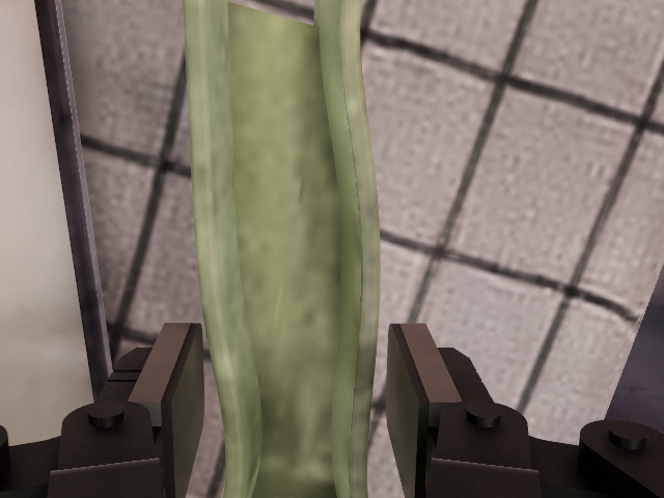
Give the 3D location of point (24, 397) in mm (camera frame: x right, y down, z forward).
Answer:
(-82, 40, 211)

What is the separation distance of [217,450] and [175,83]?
0.103 meters

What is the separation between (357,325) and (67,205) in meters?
0.088

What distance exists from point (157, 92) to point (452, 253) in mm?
88

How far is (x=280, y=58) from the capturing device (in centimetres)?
14.7

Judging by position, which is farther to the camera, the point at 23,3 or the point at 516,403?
the point at 516,403

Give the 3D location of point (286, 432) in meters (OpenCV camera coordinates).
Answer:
(-0.009, 0.038, 0.168)

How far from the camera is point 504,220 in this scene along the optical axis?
0.213m

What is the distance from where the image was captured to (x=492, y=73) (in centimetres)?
20.2

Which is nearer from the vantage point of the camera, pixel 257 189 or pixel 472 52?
pixel 257 189

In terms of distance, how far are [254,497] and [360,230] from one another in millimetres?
67

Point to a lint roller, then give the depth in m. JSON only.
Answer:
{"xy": [324, 222], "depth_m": 0.156}

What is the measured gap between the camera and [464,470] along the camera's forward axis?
9.0cm

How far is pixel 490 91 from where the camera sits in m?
0.204

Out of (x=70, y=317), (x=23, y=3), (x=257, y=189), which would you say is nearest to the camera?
(x=257, y=189)

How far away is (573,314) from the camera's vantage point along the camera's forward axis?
22.1 centimetres

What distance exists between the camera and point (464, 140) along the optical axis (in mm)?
207

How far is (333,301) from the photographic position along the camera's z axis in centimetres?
16.0
